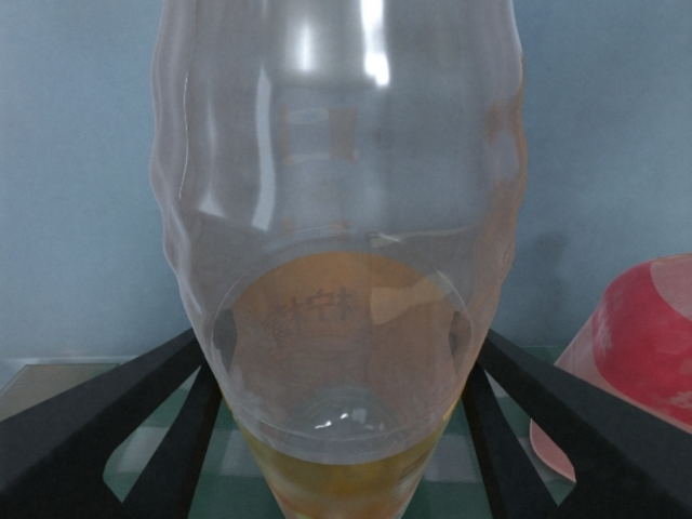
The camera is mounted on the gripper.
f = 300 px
What is the distance between the camera and the point at <678, 349>? Use millimeters. Tell me briefly.
It's about 132 mm away.
In terms of distance to the camera, which is greater: the point at <105, 488> or the point at <183, 496>? Tell me briefly.
That would be the point at <183, 496>.
Can you tell me which is farther away, the point at <12, 481> or the point at <214, 502>? Tell me briefly.
The point at <214, 502> is deeper.
The point at <105, 488> to the point at <12, 481>, how far? Use millimeters. Tell me briefly.
Around 20 mm.
Estimate depth: the point at <178, 375>. Use millimeters. Tell me briefly.
The depth is 78 mm.
How far is the point at <18, 516> from where the picture was taken? Use millimeters. Tell me briefly.
I'd say 42 mm.
